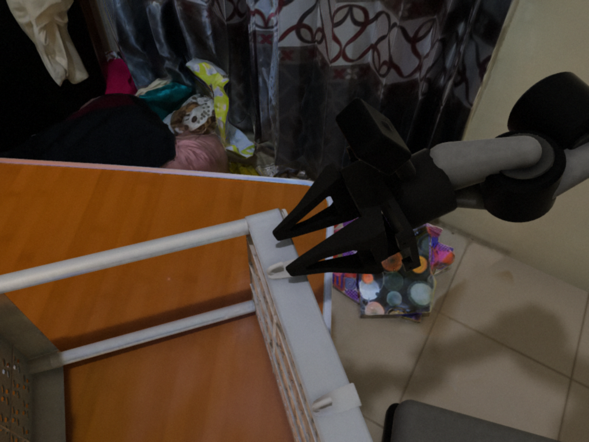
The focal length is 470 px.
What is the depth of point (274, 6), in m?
1.32
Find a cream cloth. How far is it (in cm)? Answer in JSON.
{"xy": [45, 29], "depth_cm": 137.3}
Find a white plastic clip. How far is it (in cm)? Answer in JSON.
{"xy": [320, 407], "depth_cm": 33.6}
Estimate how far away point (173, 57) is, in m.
1.68
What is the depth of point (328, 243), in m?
0.36
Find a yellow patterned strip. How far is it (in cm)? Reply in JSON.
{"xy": [213, 72], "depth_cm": 159.1}
